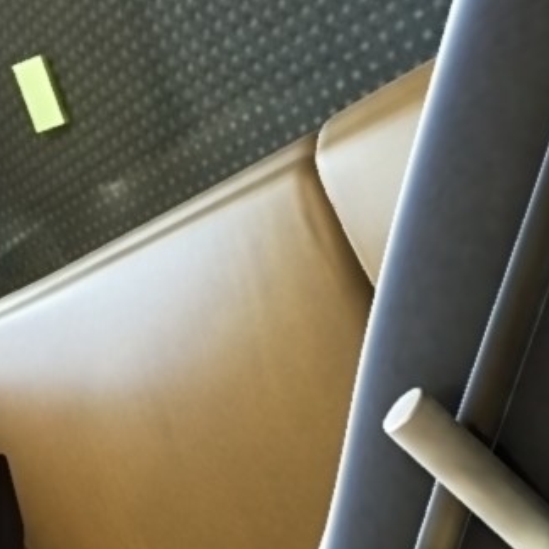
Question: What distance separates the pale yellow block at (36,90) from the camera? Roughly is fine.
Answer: About 138 centimeters.

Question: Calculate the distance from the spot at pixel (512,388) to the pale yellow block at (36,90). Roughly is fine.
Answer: About 138 centimeters.

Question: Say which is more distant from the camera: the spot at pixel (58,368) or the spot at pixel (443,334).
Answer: The spot at pixel (58,368).

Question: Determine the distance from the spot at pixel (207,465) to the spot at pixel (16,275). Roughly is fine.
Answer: About 112 centimeters.

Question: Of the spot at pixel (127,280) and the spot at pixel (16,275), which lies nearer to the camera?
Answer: The spot at pixel (127,280).

